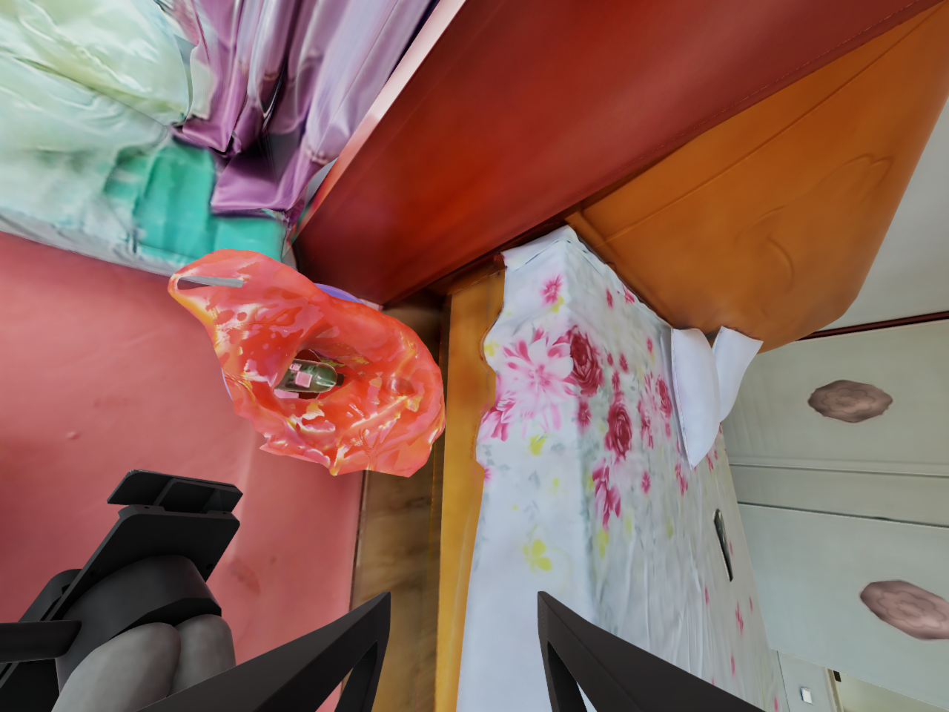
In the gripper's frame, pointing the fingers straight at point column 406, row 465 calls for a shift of 0.11 m left and 0.06 m down.
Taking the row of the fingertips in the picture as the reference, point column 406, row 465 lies above it.
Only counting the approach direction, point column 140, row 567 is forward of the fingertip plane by 0.07 m.
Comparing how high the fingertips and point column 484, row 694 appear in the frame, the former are higher.
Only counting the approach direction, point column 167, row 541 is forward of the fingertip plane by 0.08 m.
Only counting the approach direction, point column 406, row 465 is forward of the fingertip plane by 0.42 m.
